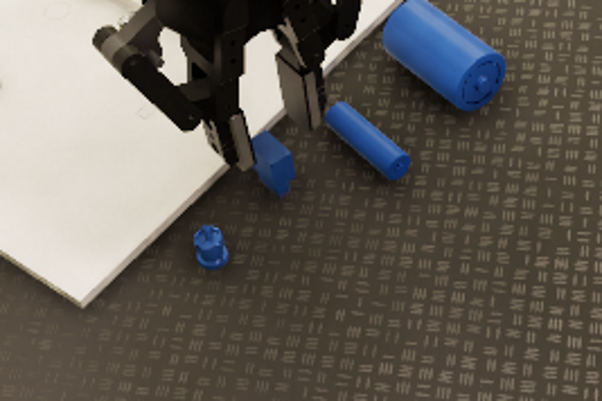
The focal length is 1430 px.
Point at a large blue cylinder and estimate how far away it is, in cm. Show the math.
Position in the image: (425, 57)
Edge pixels: (392, 15), (495, 93)
Span in pixels = sqrt((495 - 392)**2 + (93 - 15)**2) = 129 px
Actual span ~ 6.5 cm
Depth = focal length * actual span / span in pixels = 1430 * 6.5 / 129 = 72.1 cm
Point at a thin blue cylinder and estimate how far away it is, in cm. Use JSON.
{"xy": [355, 129], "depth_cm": 69.2}
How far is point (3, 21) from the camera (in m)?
0.803
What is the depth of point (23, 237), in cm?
68.6
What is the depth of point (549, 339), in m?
0.609
